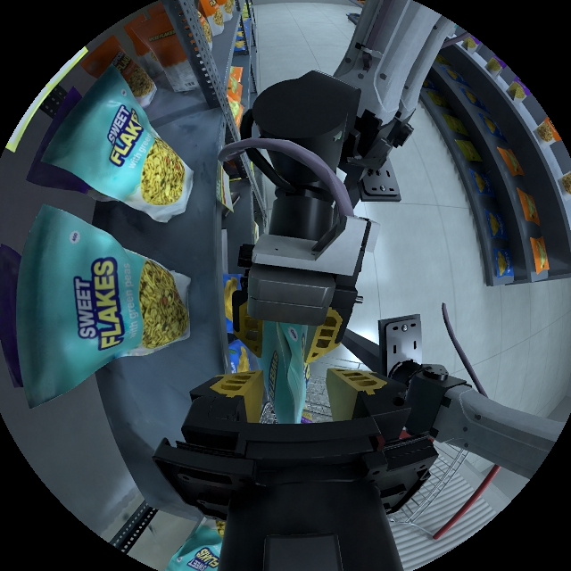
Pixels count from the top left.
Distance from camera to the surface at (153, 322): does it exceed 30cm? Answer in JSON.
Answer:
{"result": false}
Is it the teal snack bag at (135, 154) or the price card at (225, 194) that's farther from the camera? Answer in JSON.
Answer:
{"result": "price card"}
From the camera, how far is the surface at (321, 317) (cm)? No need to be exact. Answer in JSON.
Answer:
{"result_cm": 10}
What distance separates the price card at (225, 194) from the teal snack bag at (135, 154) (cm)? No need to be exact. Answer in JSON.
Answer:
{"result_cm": 21}
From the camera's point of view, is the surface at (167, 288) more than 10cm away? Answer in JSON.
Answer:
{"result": true}
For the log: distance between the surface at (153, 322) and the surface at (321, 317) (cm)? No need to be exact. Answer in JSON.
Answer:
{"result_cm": 24}
